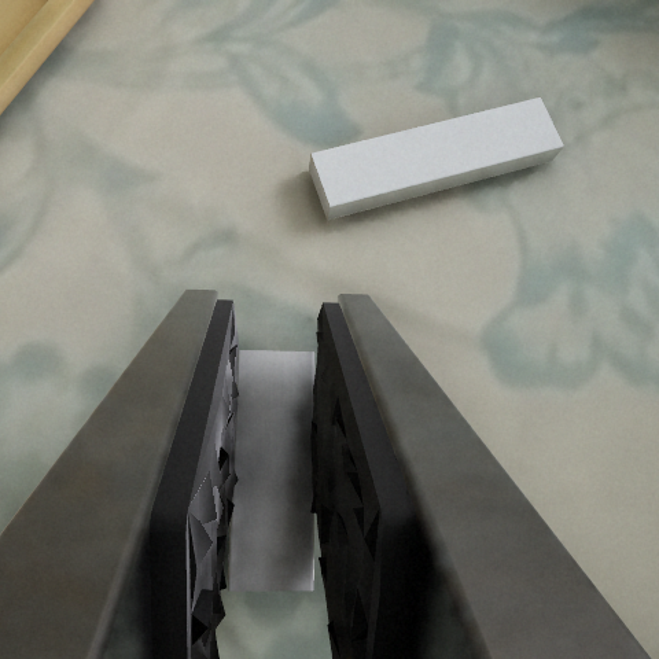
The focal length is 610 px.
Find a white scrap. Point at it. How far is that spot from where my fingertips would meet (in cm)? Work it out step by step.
Where the fingertips would meet: pixel (275, 389), depth ~ 7.8 cm
White scrap: pixel (444, 148), depth ~ 10.3 cm
Forward = object depth - fingertip depth = 10.3 - 7.8 = 2.5 cm
Right of the fingertips ~ 2.7 cm
Down from the fingertips ~ -3.8 cm
Distance = sqrt(forward**2 + right**2 + down**2) = sqrt(2.5**2 + 2.7**2 + (-3.8)**2) = 5.3 cm
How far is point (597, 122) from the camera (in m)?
0.113
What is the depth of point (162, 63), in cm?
11.0
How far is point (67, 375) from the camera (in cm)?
9.3
